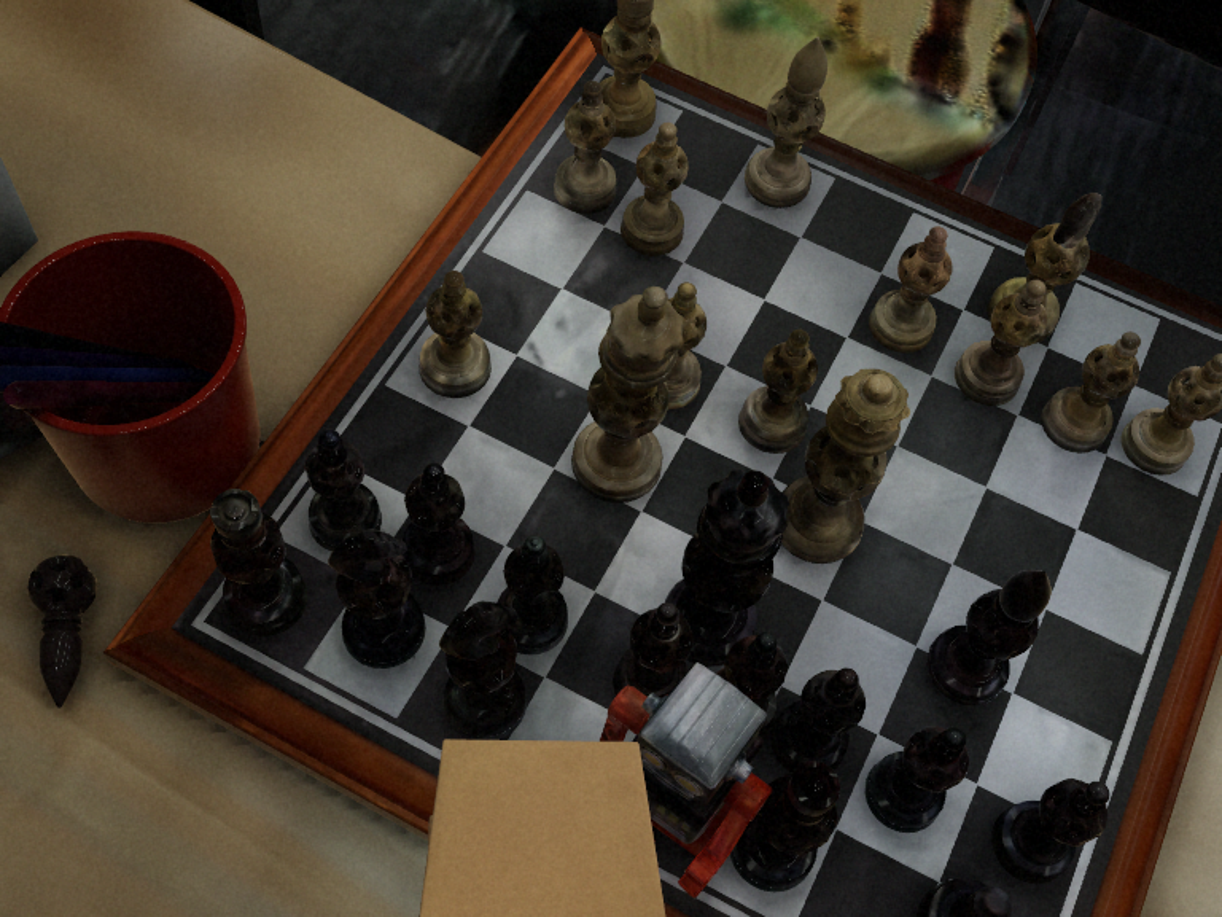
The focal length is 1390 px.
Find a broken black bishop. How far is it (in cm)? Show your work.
Location: (58, 581)
Edge pixels: (62, 554), (62, 706)
Apparent size = 706 - 554 = 152 px
Real size ~ 5.7 cm
Distance from the camera = focal length * real size / apparent size = 1390 * 5.7 / 152 = 52.1 cm
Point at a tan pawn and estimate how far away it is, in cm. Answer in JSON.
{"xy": [451, 343], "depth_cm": 55.3}
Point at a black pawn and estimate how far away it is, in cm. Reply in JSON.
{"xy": [341, 476], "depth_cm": 49.5}
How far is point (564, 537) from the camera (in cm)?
54.7
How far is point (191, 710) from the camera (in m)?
0.52
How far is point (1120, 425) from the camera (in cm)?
59.1
